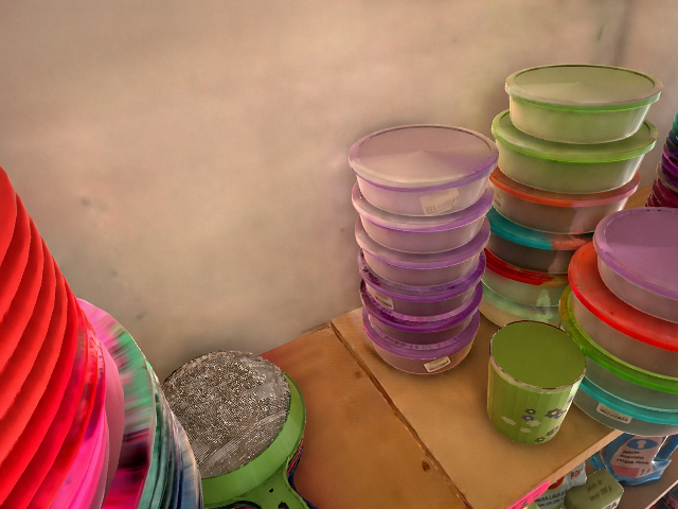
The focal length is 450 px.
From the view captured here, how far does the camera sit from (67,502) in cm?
18.4

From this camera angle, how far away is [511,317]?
0.50m

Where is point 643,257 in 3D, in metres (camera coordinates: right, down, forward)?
(0.239, 0.002, 0.340)

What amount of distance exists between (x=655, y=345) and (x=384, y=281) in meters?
0.22

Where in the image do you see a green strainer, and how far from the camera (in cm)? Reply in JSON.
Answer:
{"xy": [285, 444], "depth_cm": 38.8}

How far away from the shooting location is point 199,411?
381 mm

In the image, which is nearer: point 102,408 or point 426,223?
point 102,408

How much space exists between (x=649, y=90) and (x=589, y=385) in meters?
0.26

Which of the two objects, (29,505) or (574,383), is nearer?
(29,505)

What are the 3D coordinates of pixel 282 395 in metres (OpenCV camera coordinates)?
(-0.050, 0.125, 0.404)

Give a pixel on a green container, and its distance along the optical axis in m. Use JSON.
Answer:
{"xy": [500, 406], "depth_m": 0.389}

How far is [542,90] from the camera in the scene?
1.294ft

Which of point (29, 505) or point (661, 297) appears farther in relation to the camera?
point (661, 297)

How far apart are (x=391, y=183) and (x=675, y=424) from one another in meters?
0.31

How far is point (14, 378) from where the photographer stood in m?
0.16

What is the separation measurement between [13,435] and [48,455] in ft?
0.07

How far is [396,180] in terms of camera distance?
0.35m

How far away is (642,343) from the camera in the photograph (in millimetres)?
327

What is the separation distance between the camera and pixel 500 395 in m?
0.38
